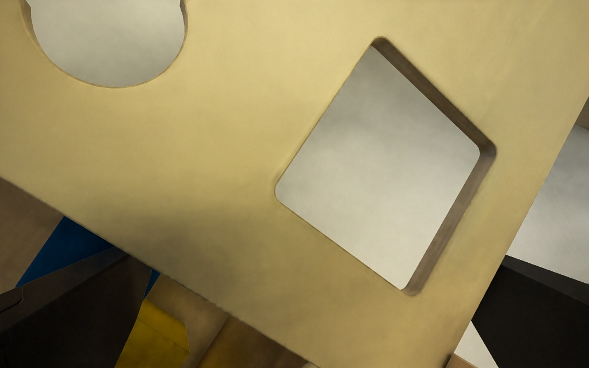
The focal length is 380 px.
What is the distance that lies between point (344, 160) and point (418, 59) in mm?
141

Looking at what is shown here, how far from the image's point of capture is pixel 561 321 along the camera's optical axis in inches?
2.86

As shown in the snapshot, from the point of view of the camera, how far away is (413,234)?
0.23m

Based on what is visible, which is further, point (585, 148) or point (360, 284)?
point (585, 148)

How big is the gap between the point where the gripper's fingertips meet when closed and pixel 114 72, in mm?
126

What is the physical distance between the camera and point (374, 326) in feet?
0.22

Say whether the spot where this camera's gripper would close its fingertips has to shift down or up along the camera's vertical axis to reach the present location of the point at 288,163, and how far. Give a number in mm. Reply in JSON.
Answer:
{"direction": "up", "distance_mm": 24}

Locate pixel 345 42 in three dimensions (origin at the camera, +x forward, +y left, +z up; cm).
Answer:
(6.4, -0.9, 2.4)

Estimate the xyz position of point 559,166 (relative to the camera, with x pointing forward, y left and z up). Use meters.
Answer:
(0.265, -0.185, 0.012)

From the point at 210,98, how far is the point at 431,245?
0.165ft

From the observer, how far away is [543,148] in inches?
3.14

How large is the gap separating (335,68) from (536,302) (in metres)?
0.06

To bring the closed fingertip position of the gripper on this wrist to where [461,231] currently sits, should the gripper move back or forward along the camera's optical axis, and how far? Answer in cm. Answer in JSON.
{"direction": "back", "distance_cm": 3.6}

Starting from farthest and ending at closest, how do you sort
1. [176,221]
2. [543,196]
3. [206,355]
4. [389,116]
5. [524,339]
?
[543,196], [389,116], [206,355], [524,339], [176,221]

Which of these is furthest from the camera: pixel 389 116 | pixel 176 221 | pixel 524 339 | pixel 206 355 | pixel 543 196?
pixel 543 196

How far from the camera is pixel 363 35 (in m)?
0.07

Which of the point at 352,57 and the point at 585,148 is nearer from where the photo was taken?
the point at 352,57

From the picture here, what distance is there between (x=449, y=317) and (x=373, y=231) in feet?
0.48

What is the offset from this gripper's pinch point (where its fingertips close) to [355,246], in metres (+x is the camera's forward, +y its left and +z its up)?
(0.105, -0.031, -0.014)

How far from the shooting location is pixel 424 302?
0.07m

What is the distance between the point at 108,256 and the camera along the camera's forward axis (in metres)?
0.09

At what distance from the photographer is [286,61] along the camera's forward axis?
0.06 metres

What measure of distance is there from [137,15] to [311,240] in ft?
0.52

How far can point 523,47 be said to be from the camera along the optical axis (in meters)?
0.08

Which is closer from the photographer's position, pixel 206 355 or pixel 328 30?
pixel 328 30

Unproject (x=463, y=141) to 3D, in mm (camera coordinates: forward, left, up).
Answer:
(237, -105, 26)

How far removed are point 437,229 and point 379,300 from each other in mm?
179
